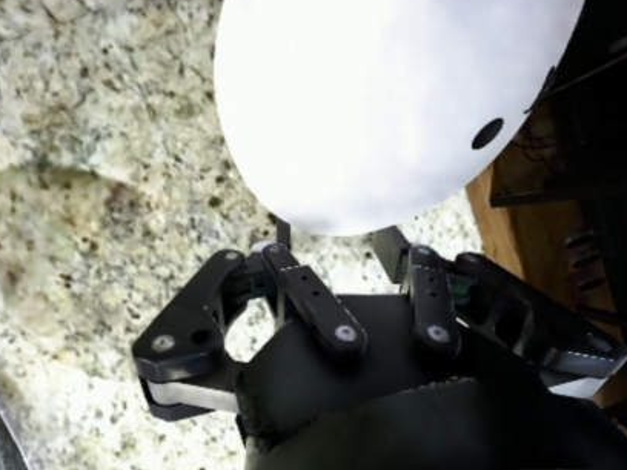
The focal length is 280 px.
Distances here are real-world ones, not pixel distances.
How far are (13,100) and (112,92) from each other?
0.059m

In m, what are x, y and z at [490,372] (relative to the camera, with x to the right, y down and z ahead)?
(0.046, 0.037, 0.073)

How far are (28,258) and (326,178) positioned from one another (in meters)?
0.207

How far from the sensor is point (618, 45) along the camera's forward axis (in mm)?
1033

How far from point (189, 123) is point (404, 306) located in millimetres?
167

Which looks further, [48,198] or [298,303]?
[48,198]

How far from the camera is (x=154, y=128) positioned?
17.4 cm

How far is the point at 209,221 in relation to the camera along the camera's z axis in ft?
0.587

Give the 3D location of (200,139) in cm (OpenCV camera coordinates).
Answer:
(-7.4, -6.1, 17.8)

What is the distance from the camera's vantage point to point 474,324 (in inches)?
4.72

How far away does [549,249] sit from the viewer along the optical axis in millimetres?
1173

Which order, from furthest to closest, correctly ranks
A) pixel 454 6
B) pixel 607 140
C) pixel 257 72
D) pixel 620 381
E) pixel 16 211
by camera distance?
pixel 620 381 → pixel 607 140 → pixel 16 211 → pixel 257 72 → pixel 454 6

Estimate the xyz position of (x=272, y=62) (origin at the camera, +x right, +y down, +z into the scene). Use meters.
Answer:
(-0.009, -0.038, 0.064)

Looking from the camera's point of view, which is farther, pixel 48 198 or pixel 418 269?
pixel 48 198

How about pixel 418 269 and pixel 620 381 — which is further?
pixel 620 381

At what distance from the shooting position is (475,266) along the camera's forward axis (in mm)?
118

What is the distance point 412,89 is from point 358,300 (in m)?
0.065

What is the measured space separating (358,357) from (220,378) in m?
0.038

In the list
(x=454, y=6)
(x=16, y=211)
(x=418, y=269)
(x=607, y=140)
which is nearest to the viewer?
(x=454, y=6)

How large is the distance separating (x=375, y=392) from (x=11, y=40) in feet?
0.882

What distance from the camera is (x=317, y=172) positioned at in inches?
3.06

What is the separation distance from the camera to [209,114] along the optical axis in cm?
17.8

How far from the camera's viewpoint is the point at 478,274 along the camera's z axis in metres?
0.116
